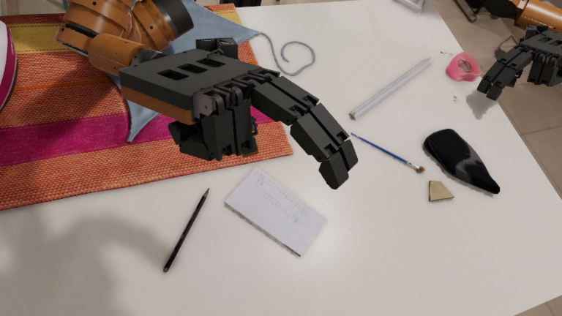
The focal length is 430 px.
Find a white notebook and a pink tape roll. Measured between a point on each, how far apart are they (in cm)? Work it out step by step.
White notebook: at (271, 197), depth ≈ 85.3 cm
Pink tape roll: at (465, 60), depth ≈ 117.1 cm
Gap in the image plane ≈ 62.5 cm
Depth gap = 117.1 − 85.3 = 31.8 cm
Total distance = √(gap in the image plane² + depth gap²) = √(62.5² + 31.8²) = 70.1 cm
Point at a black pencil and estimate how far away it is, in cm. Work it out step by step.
Pixel: (189, 224)
Edge pixels: (164, 272), (209, 188)
Size in the image = √((209 − 164)² + (272 − 188)²) = 95 px
True size ≈ 17.7 cm
Depth = focal length × true size / size in the image = 430 × 17.7 / 95 = 80.1 cm
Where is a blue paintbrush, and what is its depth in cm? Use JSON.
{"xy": [421, 168], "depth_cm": 97.5}
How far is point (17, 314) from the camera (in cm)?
66.5
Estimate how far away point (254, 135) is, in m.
0.620
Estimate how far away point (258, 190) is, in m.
0.854
